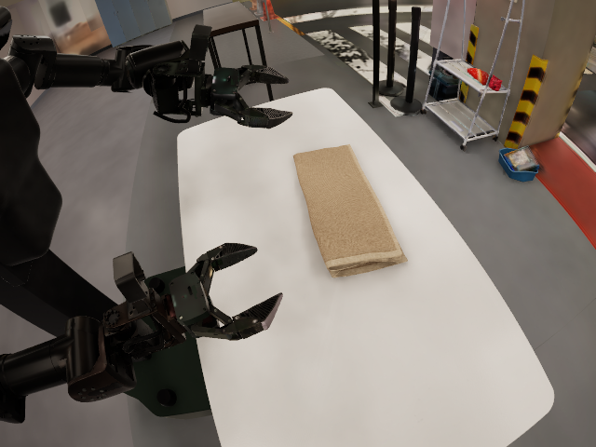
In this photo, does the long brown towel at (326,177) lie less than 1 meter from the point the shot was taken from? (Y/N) Y
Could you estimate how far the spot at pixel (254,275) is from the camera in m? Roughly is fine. 0.6 meters
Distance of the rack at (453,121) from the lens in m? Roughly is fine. 2.0 meters
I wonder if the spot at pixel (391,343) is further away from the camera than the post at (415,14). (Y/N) N
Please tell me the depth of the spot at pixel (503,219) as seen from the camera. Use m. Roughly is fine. 1.5 meters
